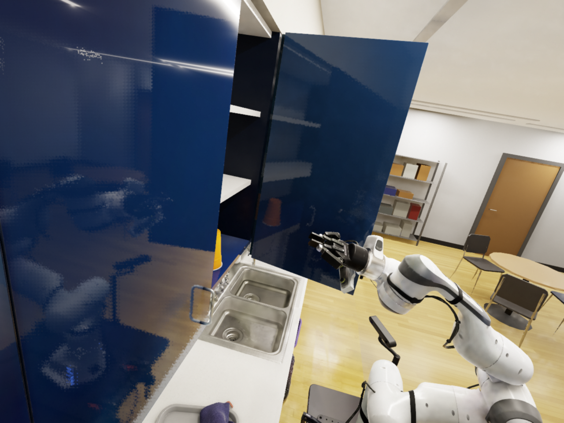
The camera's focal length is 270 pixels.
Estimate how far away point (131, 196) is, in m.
0.340
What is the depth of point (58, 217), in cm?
25.0
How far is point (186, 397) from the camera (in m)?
1.125
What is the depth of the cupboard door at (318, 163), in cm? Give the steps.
Real size ≈ 82.7 cm
Endpoints: (287, 270), (357, 37)
Size in the image = √((357 - 287)² + (270 - 37)²) = 243 px
Distance = focal length × real size / size in the image = 270 × 82.7 / 243 = 91.9 cm
